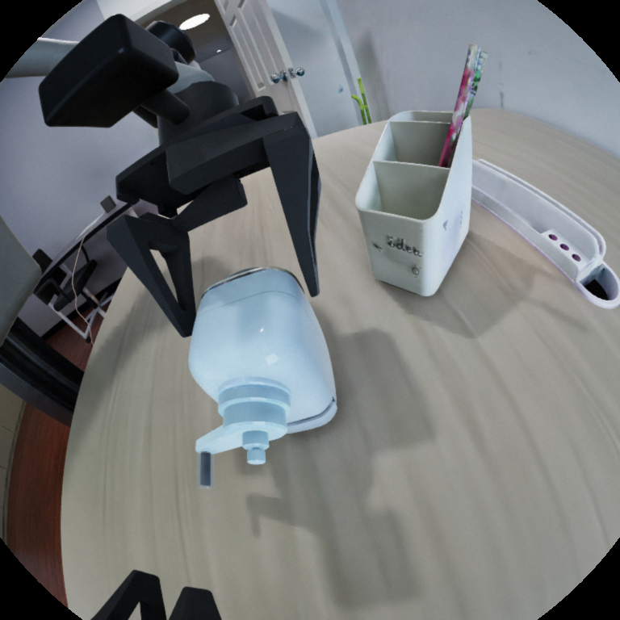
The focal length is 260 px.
Prompt: Which of these is closer to the viewer: the white pen holder at (410, 211) or the pink pencil at (455, 125)?
Response: The pink pencil.

Prompt: What's the camera depth reading for the light blue pencil sharpener at (238, 347)?
Response: About 0.101 m.

Prompt: Camera distance of the spot at (298, 483)?
Response: About 0.136 m.

Prompt: From this vantage point, how far off is the spot at (198, 90)?
Response: About 0.108 m.

Prompt: Does the camera see the spot at (228, 458) at a greater distance than the spot at (403, 156)? Reply YES or NO.
Response: NO.

Prompt: Judging from the image, how far is the light blue pencil sharpener at (238, 347) from the white pen holder at (410, 211)?
Response: About 0.166 m.

Prompt: What's the camera depth reading for the spot at (186, 479)?
Response: About 0.153 m.

Prompt: Let me check the distance from the pink pencil at (455, 125) to the spot at (403, 156).
Response: About 0.062 m.

